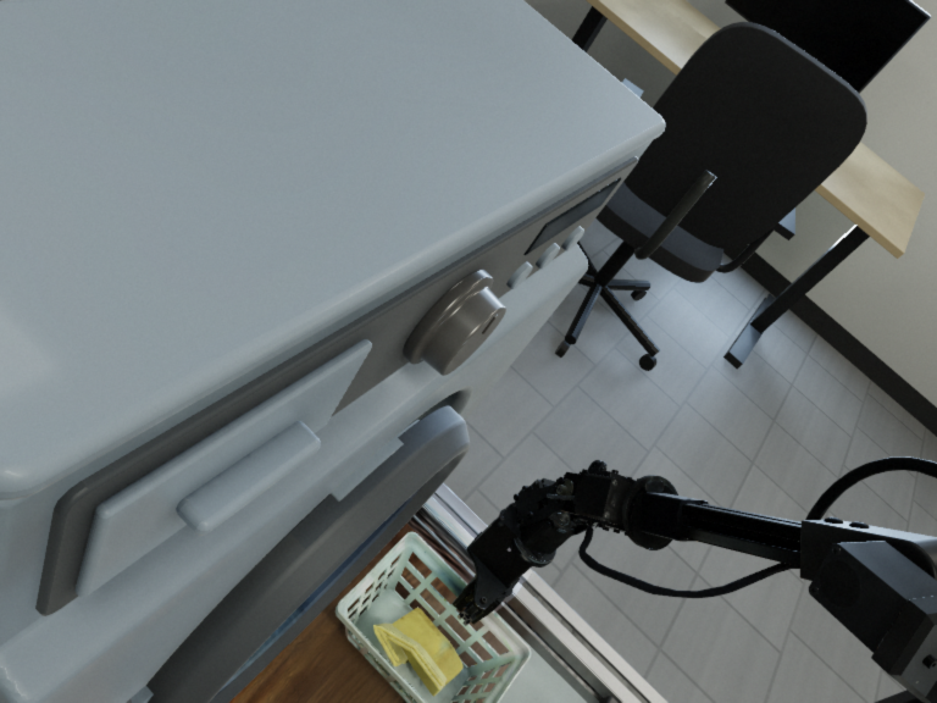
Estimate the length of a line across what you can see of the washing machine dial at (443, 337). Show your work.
Physical span ≈ 4.4 cm
Opposite edges: (418, 363), (490, 291)
Span in pixels = √((490 - 418)² + (363 - 291)²) = 102 px
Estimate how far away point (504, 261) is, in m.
0.338
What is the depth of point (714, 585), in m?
2.139
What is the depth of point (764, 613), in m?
2.160
